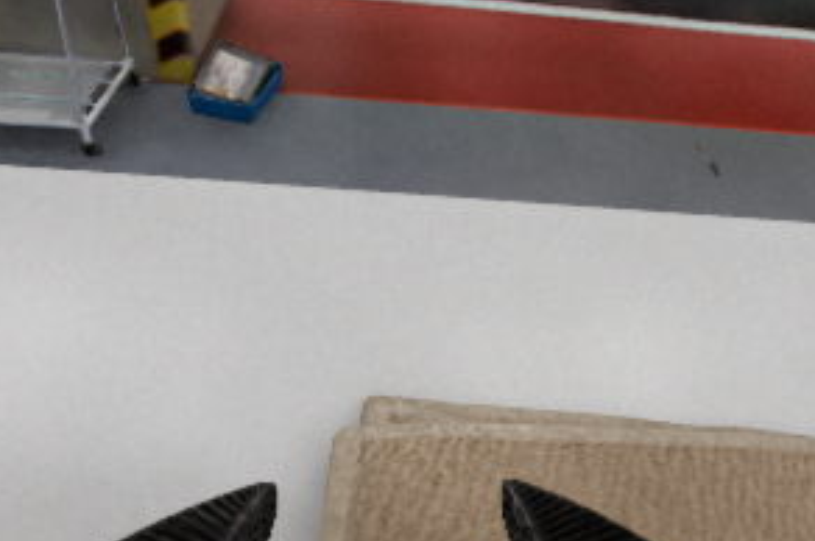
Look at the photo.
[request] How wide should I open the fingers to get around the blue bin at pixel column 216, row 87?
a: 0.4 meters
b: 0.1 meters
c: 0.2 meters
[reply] c: 0.2 meters
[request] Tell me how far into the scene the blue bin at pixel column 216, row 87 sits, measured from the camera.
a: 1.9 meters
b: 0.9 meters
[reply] a: 1.9 meters
